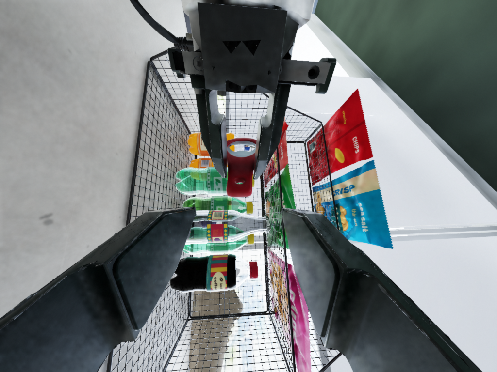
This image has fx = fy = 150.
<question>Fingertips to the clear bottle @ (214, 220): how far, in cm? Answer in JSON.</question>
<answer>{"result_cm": 15.2}</answer>
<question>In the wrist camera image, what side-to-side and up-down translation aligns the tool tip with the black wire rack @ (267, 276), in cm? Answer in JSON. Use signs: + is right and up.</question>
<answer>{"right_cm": 5.7, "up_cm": -32.2}</answer>
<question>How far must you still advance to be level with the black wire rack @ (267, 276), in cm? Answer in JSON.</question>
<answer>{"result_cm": 23.0}</answer>
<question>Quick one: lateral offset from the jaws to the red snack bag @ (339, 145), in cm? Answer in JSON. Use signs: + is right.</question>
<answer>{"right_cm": 21.3}</answer>
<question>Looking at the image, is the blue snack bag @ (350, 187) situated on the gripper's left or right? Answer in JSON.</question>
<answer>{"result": "right"}</answer>
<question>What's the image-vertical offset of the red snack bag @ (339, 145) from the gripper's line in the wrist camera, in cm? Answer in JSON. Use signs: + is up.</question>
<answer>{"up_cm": 2.2}</answer>
